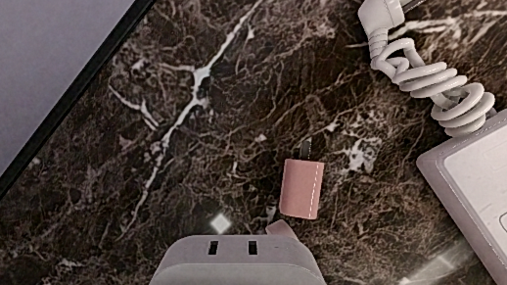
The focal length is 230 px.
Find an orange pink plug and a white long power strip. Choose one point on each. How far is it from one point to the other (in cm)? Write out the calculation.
Orange pink plug: pixel (299, 181), depth ≈ 17.2 cm
White long power strip: pixel (501, 194), depth ≈ 15.7 cm
Difference across the image ≈ 13.2 cm
Depth difference = 17.2 − 15.7 = 1.5 cm
Straight-line distance = √(difference across the image² + depth difference²) = √(13.2² + 1.5²) = 13.3 cm
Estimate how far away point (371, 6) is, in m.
0.174
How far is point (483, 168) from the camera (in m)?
0.158
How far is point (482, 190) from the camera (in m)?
0.159
